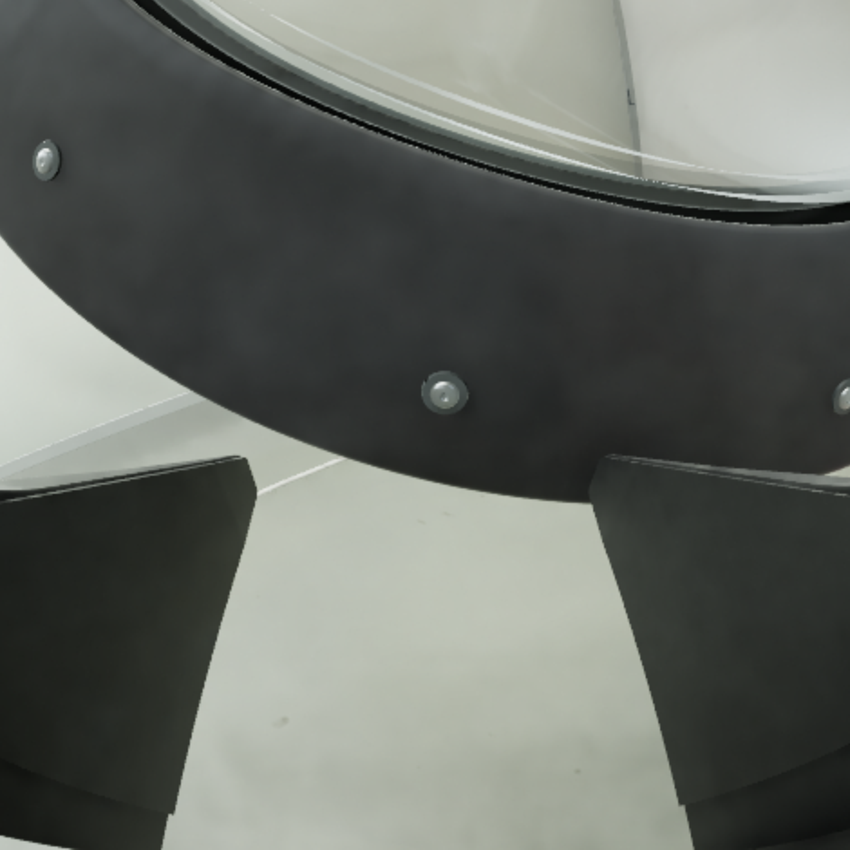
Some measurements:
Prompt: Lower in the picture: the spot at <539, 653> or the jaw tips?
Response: The spot at <539, 653> is lower in the picture.

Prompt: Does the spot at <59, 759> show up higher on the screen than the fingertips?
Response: No.

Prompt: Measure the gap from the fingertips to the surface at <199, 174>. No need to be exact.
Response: I estimate 3 in.

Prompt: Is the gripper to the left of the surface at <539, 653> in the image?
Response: yes

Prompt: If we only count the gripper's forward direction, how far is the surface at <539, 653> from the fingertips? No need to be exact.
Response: That'd be 3 in.

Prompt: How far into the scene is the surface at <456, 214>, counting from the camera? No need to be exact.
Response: The depth is 3 in.

